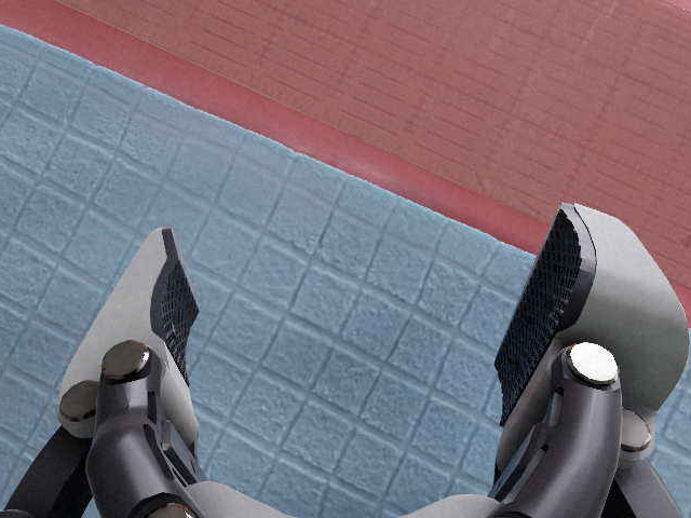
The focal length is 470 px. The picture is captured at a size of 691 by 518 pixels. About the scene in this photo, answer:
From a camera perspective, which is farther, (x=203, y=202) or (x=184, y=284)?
(x=203, y=202)

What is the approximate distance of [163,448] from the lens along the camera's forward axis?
0.230ft

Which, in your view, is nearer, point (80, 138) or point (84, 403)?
point (84, 403)

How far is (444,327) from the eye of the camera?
0.891ft

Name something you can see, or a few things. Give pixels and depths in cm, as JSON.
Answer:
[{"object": "pink cutting mat", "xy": [230, 108], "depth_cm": 28.3}]

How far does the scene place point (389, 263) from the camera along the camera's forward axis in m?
0.273

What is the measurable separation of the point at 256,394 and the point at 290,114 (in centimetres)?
16.8

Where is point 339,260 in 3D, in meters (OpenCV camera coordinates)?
(-0.004, 0.001, 0.274)

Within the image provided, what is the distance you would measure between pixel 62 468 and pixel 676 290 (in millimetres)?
313

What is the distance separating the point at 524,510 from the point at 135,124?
0.288 m

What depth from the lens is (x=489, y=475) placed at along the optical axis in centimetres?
26.8

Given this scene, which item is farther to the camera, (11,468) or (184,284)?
(11,468)

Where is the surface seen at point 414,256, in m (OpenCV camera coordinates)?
(0.040, -0.002, 0.273)

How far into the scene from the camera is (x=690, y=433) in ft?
0.880

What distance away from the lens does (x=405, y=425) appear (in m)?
0.269

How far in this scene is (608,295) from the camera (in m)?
0.079

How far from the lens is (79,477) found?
83 millimetres

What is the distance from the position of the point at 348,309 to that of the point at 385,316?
0.022 metres
